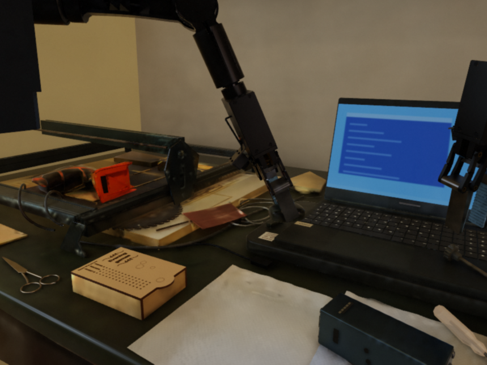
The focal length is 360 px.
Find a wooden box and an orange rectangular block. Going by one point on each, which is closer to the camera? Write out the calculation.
Wooden box: pixel (132, 280), depth ~ 46.7 cm
Orange rectangular block: pixel (118, 178), depth ~ 83.4 cm
Compare the depths: 46.7 < 83.4
Closer to the camera: wooden box
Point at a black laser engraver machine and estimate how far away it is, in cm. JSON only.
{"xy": [80, 221], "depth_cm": 59.7}
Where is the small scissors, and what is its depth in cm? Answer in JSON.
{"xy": [22, 269], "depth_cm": 53.8}
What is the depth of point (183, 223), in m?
0.68
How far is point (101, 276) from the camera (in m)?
0.47
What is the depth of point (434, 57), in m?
0.98
